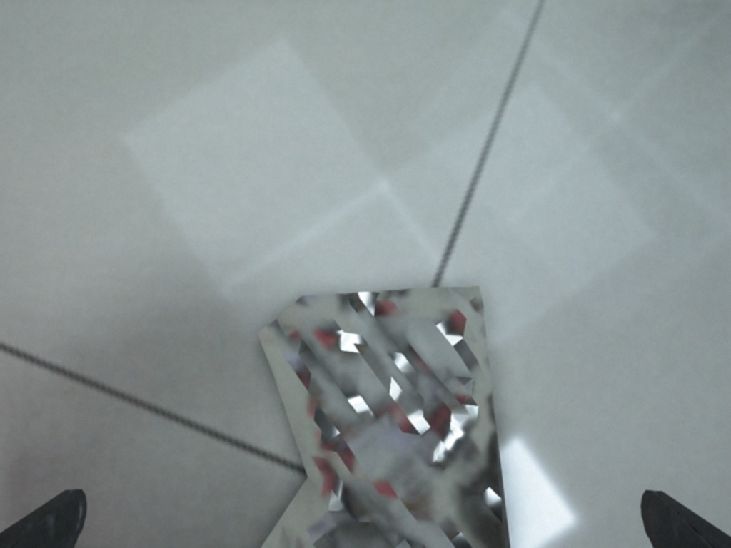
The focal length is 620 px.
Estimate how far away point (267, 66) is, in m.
0.21
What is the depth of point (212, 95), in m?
0.21
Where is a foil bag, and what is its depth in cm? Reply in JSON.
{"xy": [365, 375], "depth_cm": 17.5}
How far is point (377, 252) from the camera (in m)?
0.20
